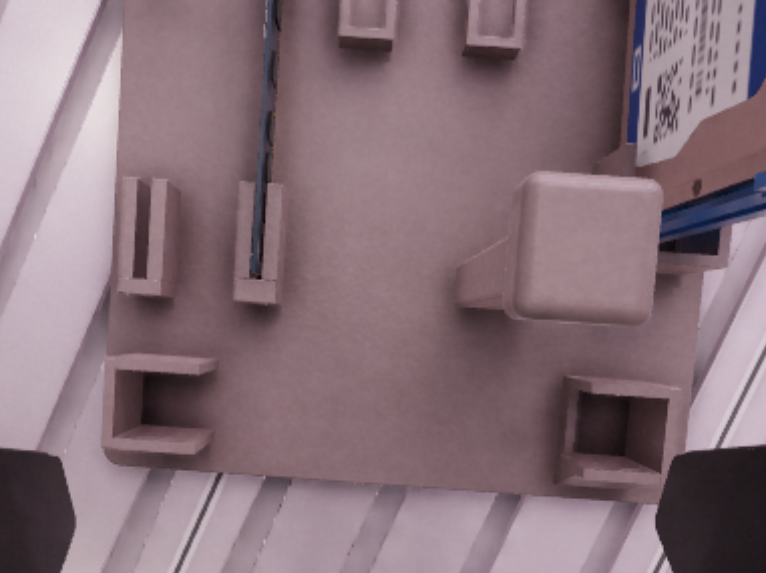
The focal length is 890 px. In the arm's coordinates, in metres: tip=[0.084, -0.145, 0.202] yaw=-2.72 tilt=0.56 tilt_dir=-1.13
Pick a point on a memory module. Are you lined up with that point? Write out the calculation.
Memory module: at (270, 23)
Spot straight below the gripper: (358, 381)
Offset right in the image ~ -0.029 m
Offset up in the image ~ 0.114 m
Image right, in the arm's axes = (cos(yaw), sin(yaw)) = (cos(-2.72), sin(-2.72)) = (-0.912, -0.409)
Image up, in the arm's axes = (-sin(yaw), cos(yaw)) = (0.409, -0.912)
Move = offset right * image right + offset up * image up = -0.029 * (-0.912, -0.409) + 0.114 * (0.409, -0.912) = (0.073, -0.092) m
New position = tip + move = (0.084, -0.145) + (0.073, -0.092) = (0.157, -0.237) m
Distance to move = sqrt(0.073**2 + (-0.092)**2) = 0.117 m
Lined up (within 0.02 m)? 0.117 >= 0.02, so no
